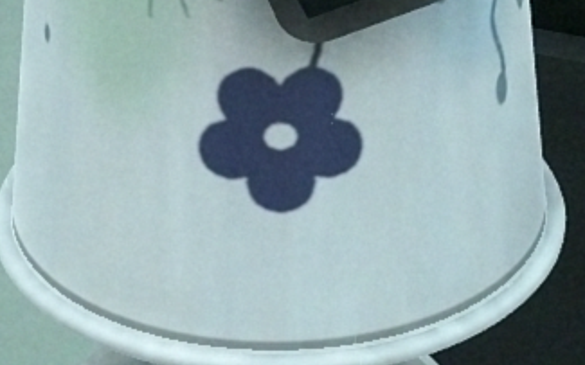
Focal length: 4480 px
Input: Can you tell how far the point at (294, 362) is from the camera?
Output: Maybe 536 mm.
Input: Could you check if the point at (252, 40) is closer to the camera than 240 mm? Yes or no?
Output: no
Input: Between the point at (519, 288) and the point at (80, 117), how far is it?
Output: Somewhere around 59 mm.
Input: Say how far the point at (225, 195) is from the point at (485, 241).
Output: 35 mm
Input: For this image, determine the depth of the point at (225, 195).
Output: Estimated at 529 mm.
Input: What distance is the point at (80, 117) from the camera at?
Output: Around 536 mm.
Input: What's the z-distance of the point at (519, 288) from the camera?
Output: I'd estimate 550 mm.
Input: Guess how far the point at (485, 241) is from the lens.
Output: Estimated at 544 mm.
